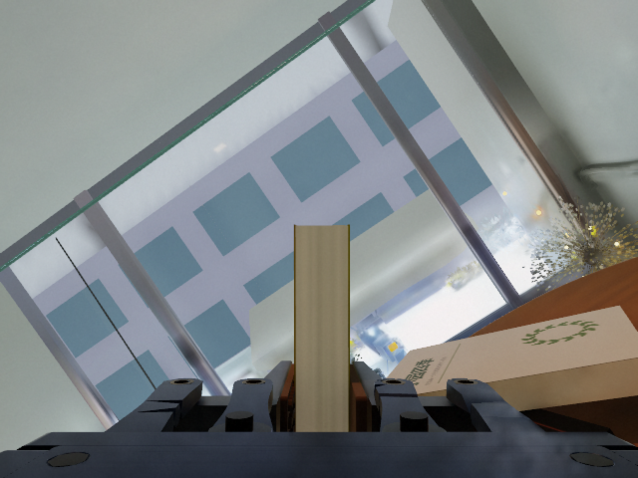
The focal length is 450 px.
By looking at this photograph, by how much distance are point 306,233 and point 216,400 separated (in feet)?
0.181

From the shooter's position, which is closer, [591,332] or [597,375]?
[597,375]

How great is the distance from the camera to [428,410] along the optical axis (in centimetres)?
11.1

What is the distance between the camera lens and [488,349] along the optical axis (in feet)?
1.421

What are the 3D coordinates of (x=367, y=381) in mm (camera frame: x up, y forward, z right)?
(-44, 138, 15)

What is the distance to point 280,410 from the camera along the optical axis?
123 mm

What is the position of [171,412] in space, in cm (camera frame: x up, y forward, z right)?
(-3.4, 8.8, -2.9)

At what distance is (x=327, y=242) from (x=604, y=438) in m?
0.093

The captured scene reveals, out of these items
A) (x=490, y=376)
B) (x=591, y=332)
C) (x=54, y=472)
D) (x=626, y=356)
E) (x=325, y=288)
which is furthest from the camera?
(x=591, y=332)

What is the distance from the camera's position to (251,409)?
0.090 meters

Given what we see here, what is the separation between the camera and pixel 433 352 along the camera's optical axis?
19.24 inches

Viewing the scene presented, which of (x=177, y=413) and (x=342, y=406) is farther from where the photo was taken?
(x=342, y=406)

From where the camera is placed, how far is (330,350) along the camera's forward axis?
0.142 m

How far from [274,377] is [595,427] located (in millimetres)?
247

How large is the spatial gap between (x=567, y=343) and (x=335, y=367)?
0.313 meters

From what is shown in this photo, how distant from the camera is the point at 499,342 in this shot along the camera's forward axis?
17.48 inches

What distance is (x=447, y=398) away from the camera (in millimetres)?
118
